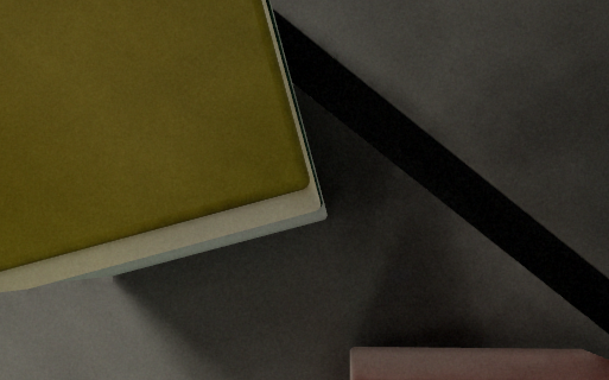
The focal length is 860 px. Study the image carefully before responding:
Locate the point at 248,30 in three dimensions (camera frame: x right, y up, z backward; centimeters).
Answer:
(-0.6, 1.7, -8.9)

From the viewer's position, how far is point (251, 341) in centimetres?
18.6

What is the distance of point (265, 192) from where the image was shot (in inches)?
3.47

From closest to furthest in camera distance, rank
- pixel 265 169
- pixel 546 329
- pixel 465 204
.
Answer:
pixel 265 169
pixel 546 329
pixel 465 204

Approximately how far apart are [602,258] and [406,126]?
0.169ft

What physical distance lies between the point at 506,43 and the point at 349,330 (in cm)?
7.1

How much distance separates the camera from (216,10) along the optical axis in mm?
90

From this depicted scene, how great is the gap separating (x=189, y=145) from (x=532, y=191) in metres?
0.115

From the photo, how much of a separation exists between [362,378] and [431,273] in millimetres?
52

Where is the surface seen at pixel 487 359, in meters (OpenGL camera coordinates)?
(0.035, -0.032, -0.164)

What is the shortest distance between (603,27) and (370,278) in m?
0.074

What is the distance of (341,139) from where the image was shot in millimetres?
189

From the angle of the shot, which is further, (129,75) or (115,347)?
(115,347)

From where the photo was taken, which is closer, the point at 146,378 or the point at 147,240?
the point at 147,240

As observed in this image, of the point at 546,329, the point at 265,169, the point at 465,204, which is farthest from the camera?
the point at 465,204

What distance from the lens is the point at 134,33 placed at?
0.295ft

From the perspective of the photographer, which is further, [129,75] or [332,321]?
[332,321]

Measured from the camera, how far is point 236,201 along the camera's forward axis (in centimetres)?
8.8

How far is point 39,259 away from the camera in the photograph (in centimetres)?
8.9

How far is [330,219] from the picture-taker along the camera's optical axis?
18.7 cm

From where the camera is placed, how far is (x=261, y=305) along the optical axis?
0.613 feet

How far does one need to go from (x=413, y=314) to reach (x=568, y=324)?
3.3 cm

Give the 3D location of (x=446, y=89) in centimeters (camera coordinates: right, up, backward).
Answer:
(3.1, 2.2, -18.8)
